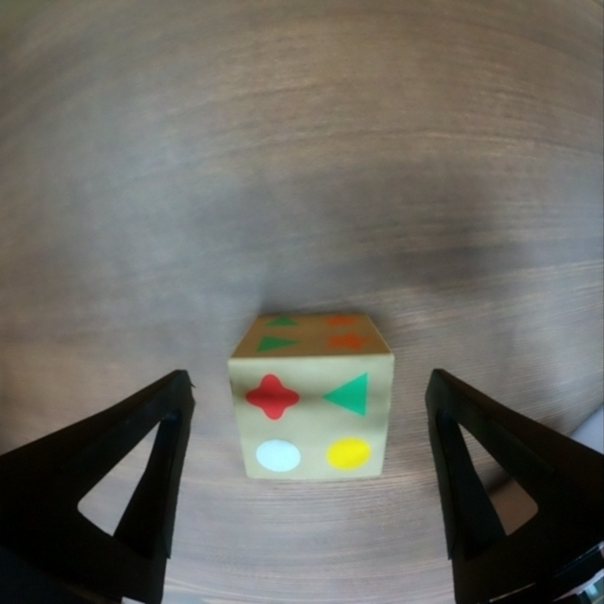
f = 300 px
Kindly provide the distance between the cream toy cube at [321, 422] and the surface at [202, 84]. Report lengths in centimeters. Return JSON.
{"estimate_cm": 15.2}

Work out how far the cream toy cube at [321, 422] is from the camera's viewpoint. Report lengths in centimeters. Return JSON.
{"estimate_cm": 8.8}

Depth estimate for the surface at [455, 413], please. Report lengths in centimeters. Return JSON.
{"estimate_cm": 7.2}

